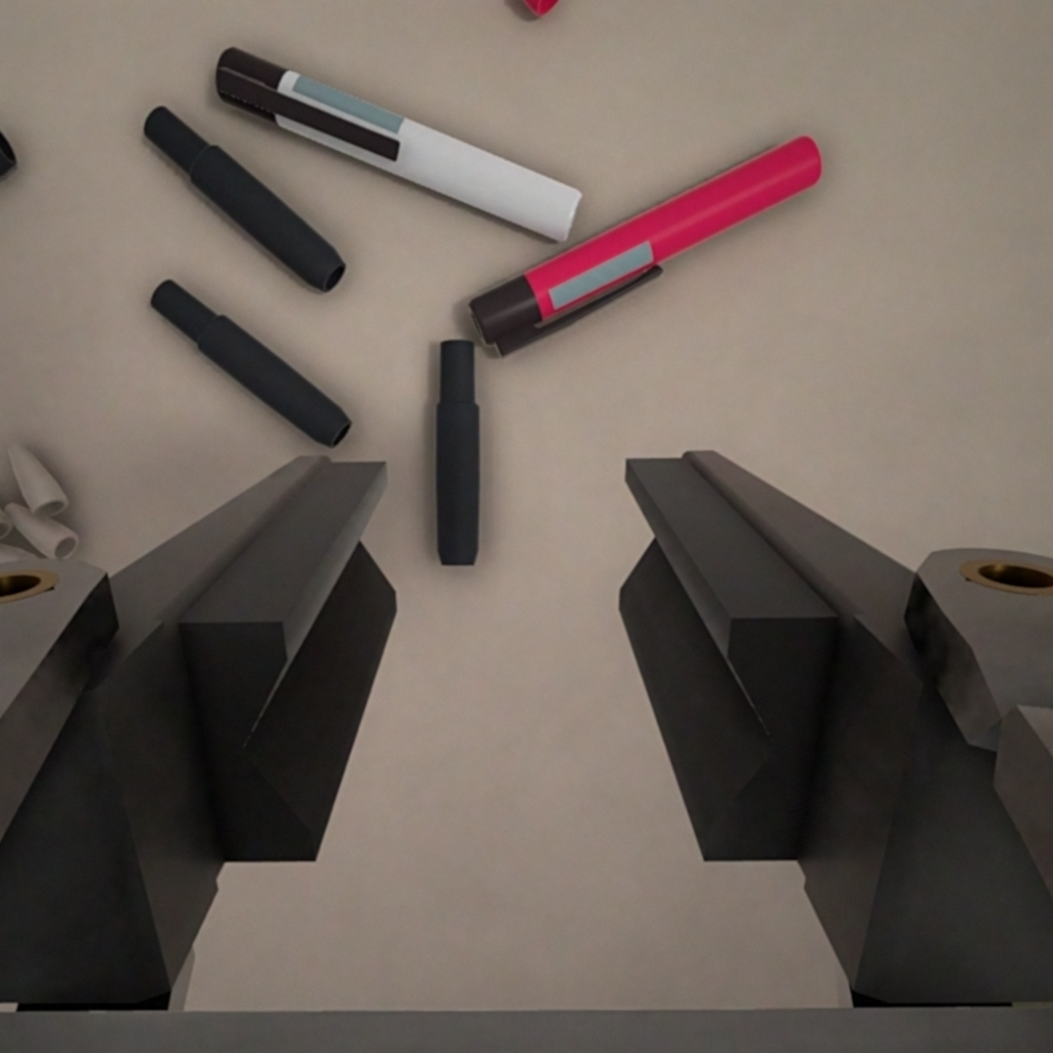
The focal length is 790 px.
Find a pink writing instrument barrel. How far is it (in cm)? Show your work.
Pixel: (502, 323)
Endpoints: (478, 333), (821, 162)
Span in the image = √((821 − 478)² + (333 − 162)²) = 383 px
Actual span ≈ 8.3 cm
Depth = focal length × actual span / span in the image = 790 × 8.3 / 383 = 17.1 cm
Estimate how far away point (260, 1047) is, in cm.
2.4
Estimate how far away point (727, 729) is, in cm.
6.7
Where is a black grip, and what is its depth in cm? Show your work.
Pixel: (454, 502)
Endpoints: (457, 339), (457, 565)
Span in the image = 565 − 339 = 226 px
Actual span ≈ 5.0 cm
Depth = focal length × actual span / span in the image = 790 × 5.0 / 226 = 17.5 cm
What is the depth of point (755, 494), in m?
0.083
